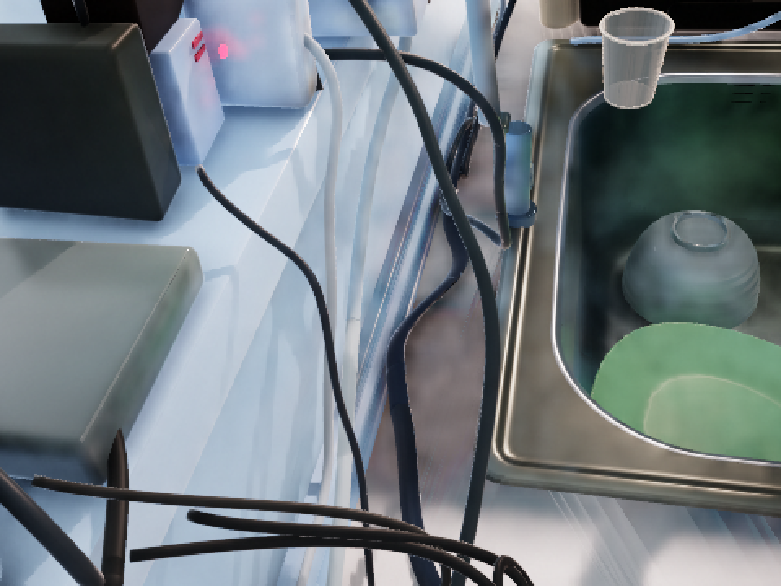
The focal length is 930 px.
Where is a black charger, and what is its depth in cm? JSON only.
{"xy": [10, 103], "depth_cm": 40.4}
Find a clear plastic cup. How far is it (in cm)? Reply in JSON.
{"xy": [637, 48], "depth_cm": 84.3}
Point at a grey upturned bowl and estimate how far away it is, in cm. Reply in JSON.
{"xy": [716, 285], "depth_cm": 88.2}
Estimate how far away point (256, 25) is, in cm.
45.7
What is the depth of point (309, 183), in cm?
48.4
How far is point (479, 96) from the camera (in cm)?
52.5
